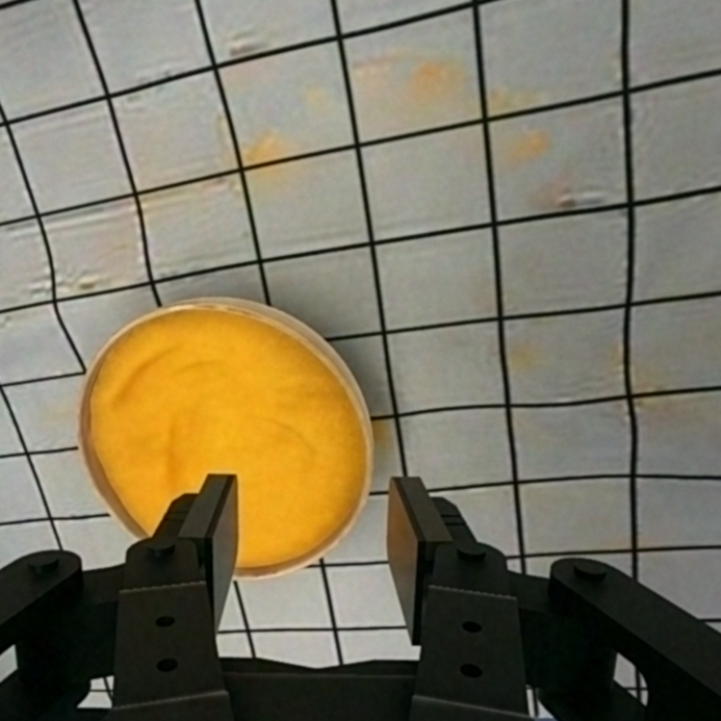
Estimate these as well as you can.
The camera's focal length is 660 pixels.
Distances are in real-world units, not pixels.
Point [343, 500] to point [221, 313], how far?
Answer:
8.5 cm
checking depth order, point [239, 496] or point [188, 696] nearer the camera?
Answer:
Point [188, 696]
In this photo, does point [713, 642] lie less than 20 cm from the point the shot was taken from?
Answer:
Yes
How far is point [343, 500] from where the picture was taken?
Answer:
25.1 cm
